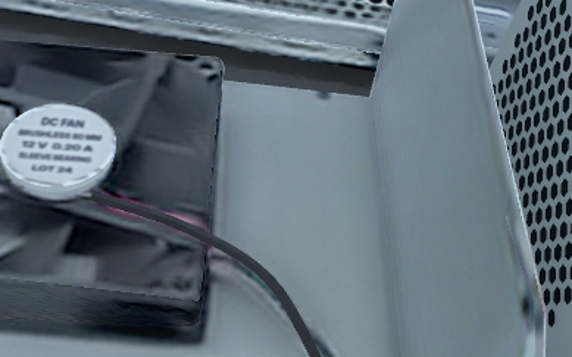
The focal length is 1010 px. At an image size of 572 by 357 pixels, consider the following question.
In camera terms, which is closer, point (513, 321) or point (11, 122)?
point (513, 321)

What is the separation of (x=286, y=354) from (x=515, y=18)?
0.339 feet

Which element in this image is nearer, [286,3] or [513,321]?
[513,321]

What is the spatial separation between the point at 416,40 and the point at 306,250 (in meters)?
0.06

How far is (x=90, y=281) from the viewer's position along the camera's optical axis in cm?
23.4

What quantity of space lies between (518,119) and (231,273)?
0.266 feet

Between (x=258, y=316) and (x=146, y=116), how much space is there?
61 mm

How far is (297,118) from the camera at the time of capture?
0.988 feet

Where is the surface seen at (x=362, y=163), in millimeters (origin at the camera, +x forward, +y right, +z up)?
(293, 22, 4)

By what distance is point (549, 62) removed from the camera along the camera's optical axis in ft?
0.78

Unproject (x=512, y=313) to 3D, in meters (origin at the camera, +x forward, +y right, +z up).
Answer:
(0.183, 0.040, -0.024)

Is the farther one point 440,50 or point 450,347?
point 440,50

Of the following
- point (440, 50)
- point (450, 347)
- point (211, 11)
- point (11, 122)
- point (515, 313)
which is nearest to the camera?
point (515, 313)

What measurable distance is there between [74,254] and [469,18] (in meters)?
0.10

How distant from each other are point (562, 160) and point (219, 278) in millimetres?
88

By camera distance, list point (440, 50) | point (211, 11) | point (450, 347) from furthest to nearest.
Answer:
point (211, 11) → point (440, 50) → point (450, 347)

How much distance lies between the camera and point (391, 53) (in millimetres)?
287

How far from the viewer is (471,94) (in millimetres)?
216

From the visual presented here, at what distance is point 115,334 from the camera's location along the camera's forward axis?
0.24 meters

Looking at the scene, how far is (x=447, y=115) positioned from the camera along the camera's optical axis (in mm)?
230

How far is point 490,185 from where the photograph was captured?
0.20 metres

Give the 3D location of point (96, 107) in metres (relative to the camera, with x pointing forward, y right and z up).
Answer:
(0.267, -0.050, 0.019)

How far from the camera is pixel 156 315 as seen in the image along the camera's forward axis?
24.2cm
